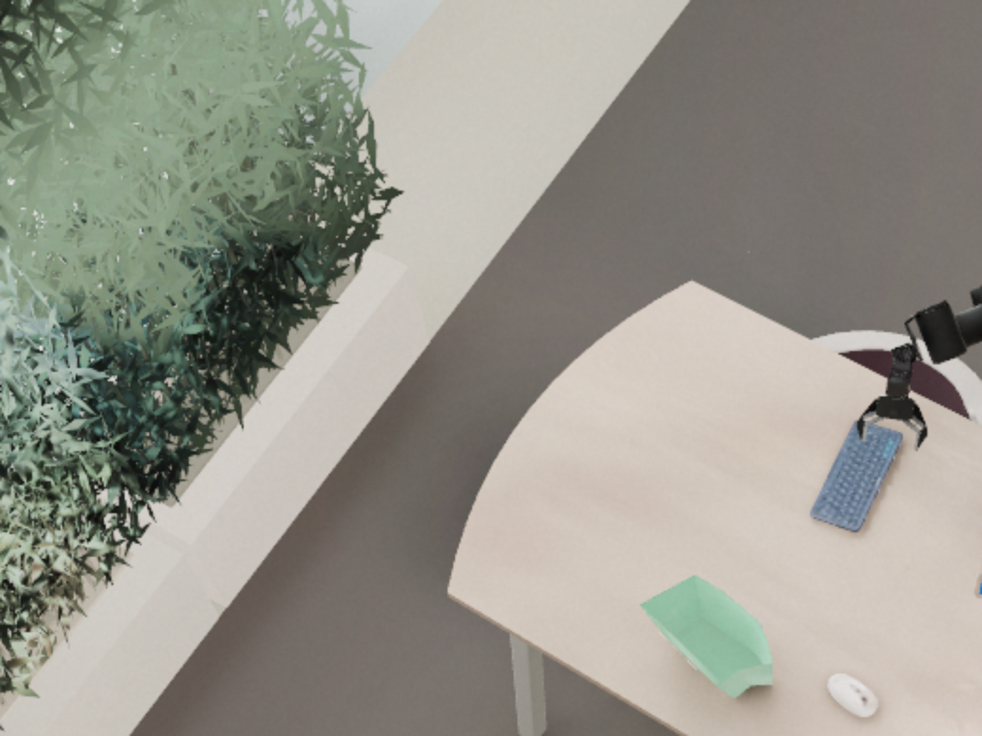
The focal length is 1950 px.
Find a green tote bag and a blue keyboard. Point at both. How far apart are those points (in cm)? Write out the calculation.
Green tote bag: at (707, 621), depth ≈ 431.0 cm
Blue keyboard: at (863, 478), depth ≈ 441.4 cm
Offset across the image ≈ 48.6 cm
Depth offset = 441.4 - 431.0 = 10.4 cm
Distance = sqrt(offset across the image^2 + depth offset^2) = sqrt(48.6^2 + 10.4^2) = 49.7 cm
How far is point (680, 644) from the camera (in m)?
4.21
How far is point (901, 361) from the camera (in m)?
4.15
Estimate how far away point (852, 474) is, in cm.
442.3
